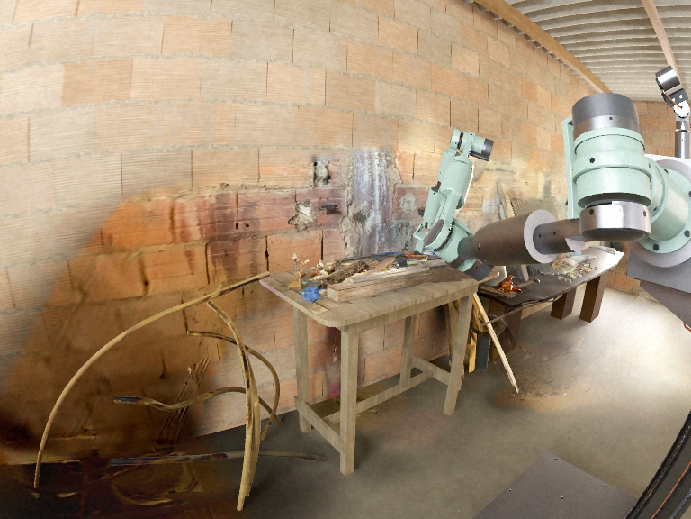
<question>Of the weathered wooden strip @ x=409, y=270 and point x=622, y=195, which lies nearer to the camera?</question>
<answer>point x=622, y=195</answer>
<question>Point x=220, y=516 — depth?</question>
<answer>1.11 m</answer>
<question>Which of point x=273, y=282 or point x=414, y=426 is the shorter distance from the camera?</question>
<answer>point x=273, y=282</answer>
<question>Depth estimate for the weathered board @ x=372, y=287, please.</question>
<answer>1.30 m</answer>
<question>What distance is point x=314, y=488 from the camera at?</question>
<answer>1.32 m</answer>
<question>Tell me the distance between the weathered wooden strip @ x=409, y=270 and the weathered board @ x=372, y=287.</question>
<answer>0.21 m</answer>
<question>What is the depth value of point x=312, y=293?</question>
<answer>1.27 m</answer>
